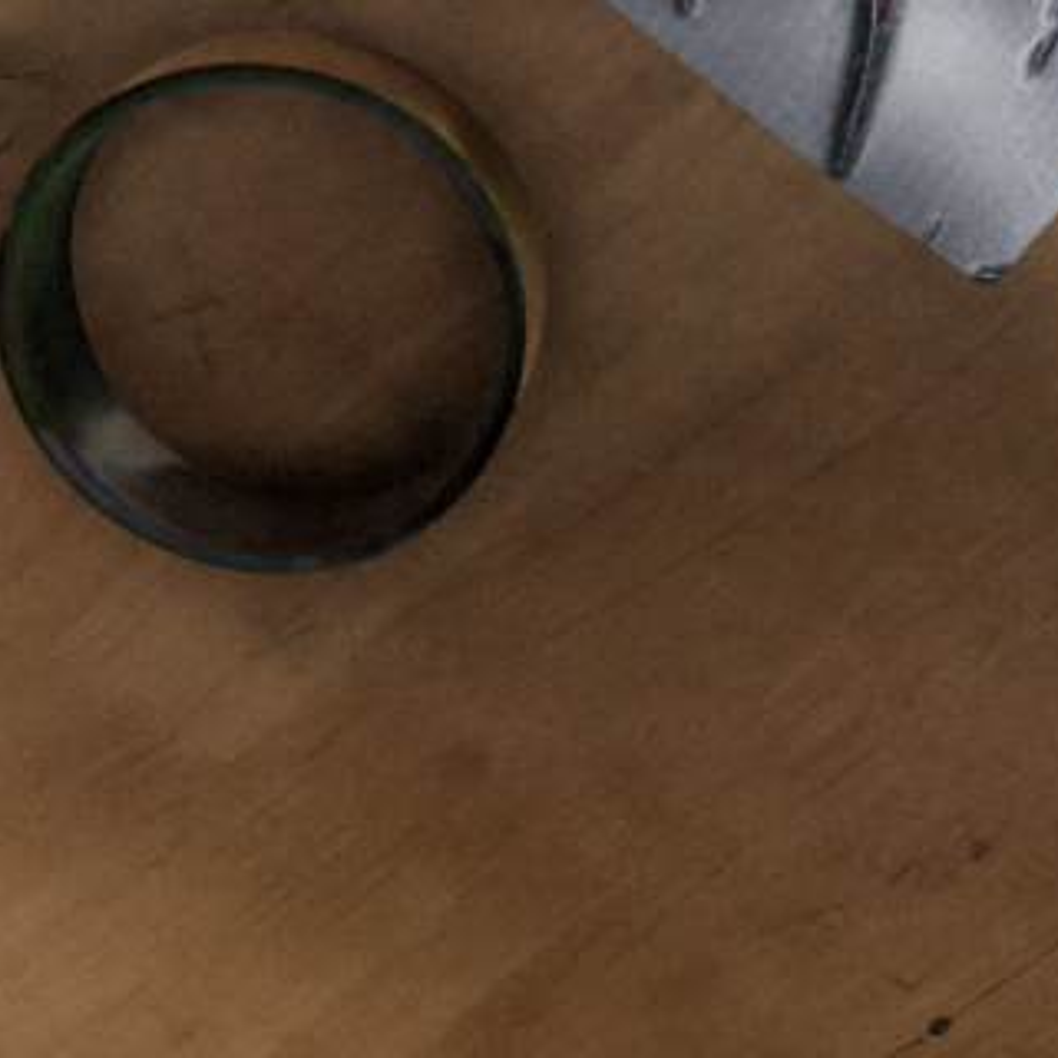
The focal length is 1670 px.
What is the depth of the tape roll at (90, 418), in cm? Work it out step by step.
True size ~ 8.6 cm
Edges: (146, 542), (390, 53)
Size in pixels = sqrt((390 - 146)**2 + (542 - 53)**2) = 546 px
Depth = focal length * true size / size in pixels = 1670 * 8.6 / 546 = 26.3 cm
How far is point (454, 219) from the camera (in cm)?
27.1
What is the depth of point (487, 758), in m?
0.32
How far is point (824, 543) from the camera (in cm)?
30.2
